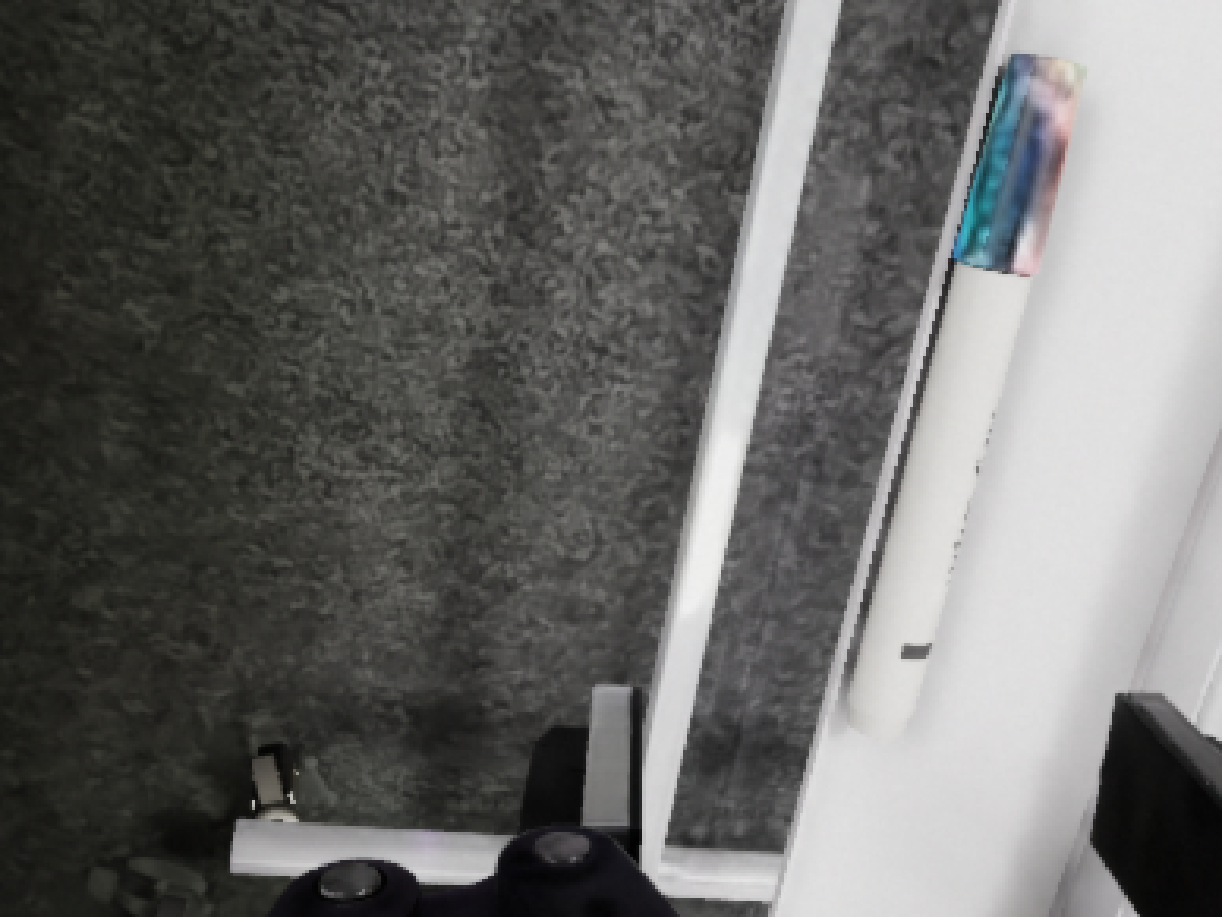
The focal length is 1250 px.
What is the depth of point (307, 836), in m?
0.91
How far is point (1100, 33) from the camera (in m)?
0.23
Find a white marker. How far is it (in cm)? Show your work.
Position in the image: (959, 436)
Opposite edges: (876, 740), (994, 271)
Apparent span = sqrt((994 - 876)^2 + (740 - 271)^2) = 484 px
Real span: about 9.8 cm
Distance = focal length * real span / apparent span = 1250 * 9.8 / 484 = 25.3 cm
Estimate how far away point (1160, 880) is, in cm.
14.6
